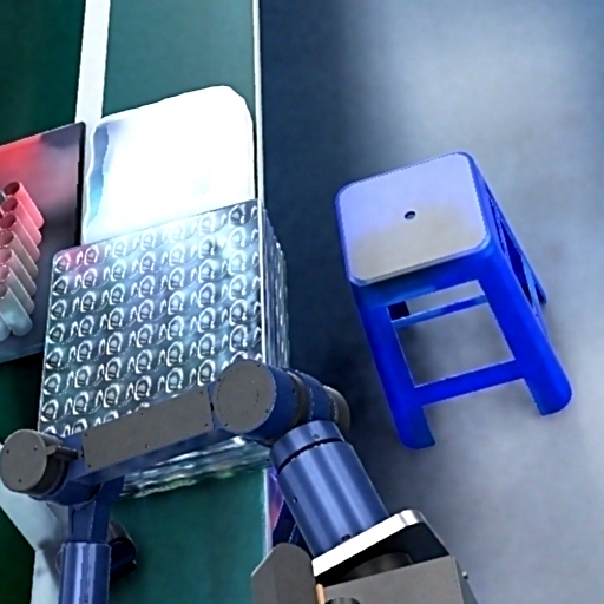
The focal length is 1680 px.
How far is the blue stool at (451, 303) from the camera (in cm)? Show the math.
Actual span ~ 45.1 cm
Edges: (408, 166), (479, 390)
Span in the image = sqrt((479 - 408)**2 + (390 - 166)**2) = 235 px
Depth = focal length * actual span / span in the image = 1680 * 45.1 / 235 = 322.4 cm
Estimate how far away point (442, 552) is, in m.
1.829
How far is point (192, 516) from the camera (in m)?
2.426
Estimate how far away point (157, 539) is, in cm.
242.3
